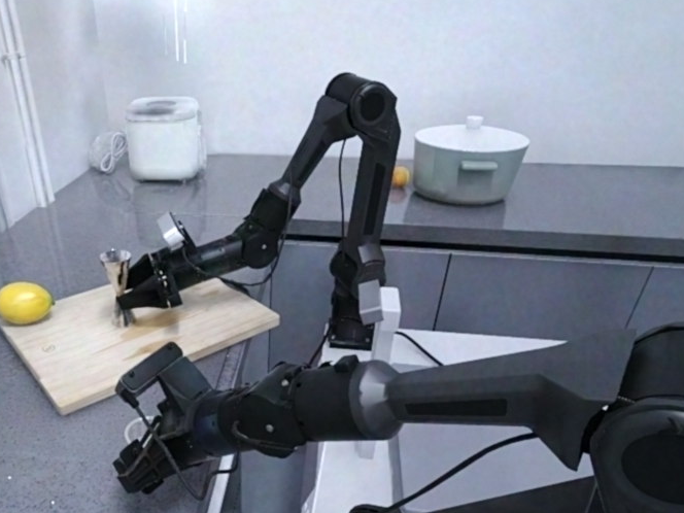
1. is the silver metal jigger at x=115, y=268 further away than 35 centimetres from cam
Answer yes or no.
Yes.
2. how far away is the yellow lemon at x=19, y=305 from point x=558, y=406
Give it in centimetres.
75
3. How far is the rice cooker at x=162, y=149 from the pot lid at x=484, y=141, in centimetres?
80
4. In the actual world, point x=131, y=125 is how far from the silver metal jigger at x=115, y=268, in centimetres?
82
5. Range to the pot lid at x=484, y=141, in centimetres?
142
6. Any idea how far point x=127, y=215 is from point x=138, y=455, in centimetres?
93
